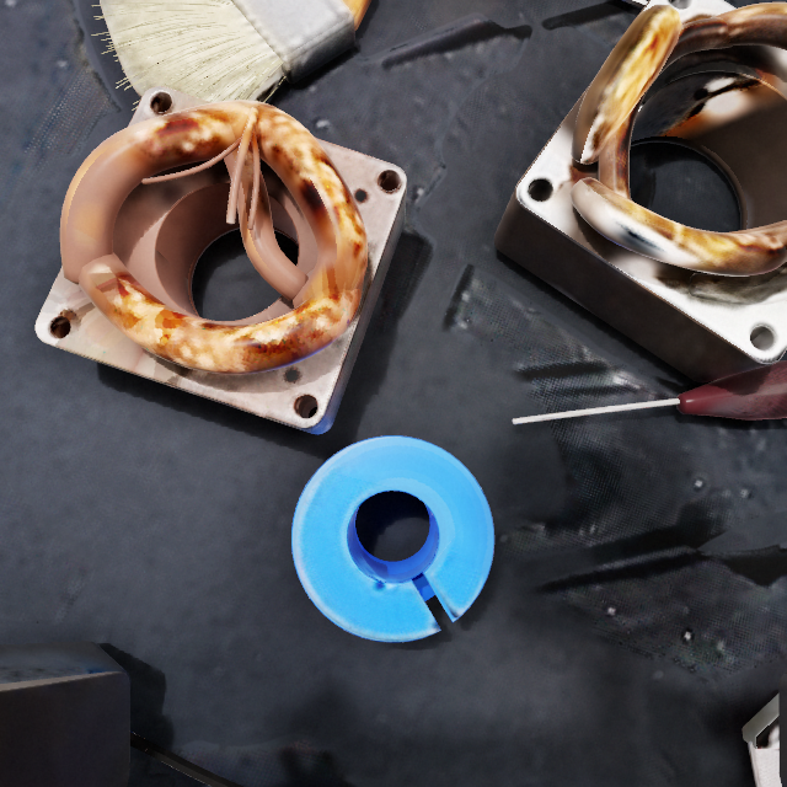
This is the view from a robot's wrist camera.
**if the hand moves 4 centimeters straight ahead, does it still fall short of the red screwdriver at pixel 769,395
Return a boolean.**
True

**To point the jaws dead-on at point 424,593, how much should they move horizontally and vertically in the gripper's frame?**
Right 0.1 centimeters, down 1.0 centimeters

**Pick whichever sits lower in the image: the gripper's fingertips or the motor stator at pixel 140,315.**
The gripper's fingertips

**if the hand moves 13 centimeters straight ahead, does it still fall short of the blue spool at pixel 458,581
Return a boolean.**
False

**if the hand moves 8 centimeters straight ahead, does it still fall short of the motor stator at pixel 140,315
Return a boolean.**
False

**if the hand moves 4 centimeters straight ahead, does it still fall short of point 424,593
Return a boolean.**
True

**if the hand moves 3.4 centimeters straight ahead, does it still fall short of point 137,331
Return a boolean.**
True

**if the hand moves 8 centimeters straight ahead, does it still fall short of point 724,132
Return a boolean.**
True

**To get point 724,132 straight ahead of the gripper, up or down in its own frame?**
Up

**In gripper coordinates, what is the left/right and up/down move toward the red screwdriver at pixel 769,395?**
Right 10.0 centimeters, up 4.1 centimeters

